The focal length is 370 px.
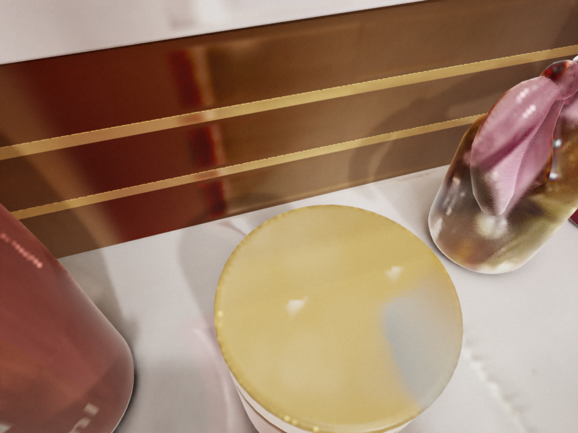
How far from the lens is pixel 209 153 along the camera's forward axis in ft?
0.624

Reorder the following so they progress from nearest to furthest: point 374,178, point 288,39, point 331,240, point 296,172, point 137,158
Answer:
point 331,240, point 288,39, point 137,158, point 296,172, point 374,178

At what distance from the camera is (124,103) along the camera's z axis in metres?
0.157

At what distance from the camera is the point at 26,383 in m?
0.100

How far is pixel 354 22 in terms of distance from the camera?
0.528ft

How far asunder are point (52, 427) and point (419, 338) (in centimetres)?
11.7

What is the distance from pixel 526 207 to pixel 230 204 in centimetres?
15.1

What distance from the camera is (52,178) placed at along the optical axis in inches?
6.83

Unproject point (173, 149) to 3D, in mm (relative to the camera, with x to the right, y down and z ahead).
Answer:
(-56, -33, 182)

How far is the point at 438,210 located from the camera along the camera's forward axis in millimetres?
203

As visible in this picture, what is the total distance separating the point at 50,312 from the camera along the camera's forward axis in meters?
0.105

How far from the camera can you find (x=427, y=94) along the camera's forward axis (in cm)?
20.5

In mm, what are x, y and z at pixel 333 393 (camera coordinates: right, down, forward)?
(12, 46, 97)

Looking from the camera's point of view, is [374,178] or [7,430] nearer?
[7,430]

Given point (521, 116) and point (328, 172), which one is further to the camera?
point (328, 172)

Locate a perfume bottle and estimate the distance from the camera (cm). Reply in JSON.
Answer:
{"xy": [520, 200], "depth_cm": 15.7}

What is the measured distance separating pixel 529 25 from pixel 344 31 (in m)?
0.104

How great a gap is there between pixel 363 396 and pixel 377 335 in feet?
0.057
